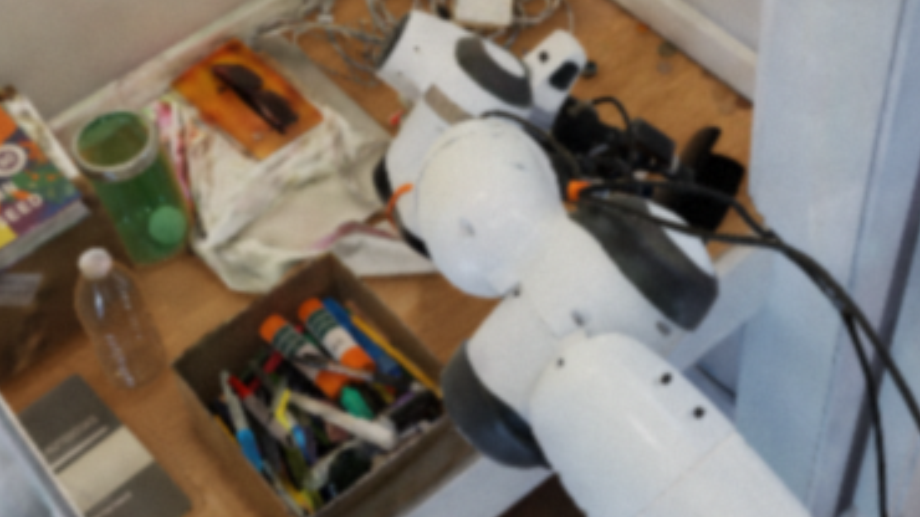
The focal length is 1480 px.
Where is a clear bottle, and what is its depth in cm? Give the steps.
Pixel: (120, 341)
Endpoints: (89, 340), (151, 315)
Size in the image = sqrt((151 - 89)**2 + (340 - 315)**2) = 67 px
Actual size ~ 6.5 cm
Depth = focal length * actual size / size in the image = 1480 * 6.5 / 67 = 143.6 cm
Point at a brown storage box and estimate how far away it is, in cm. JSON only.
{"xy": [217, 354], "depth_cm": 146.0}
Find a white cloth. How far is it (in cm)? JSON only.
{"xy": [217, 165], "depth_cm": 166.0}
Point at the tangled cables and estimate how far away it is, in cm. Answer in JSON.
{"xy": [376, 21], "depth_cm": 172.8}
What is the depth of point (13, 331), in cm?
150.6
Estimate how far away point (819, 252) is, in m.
1.542
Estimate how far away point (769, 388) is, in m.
1.829
